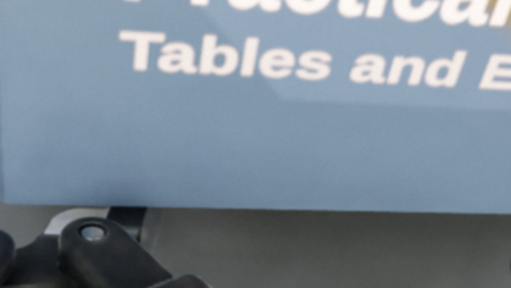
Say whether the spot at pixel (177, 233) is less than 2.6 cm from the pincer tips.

nope

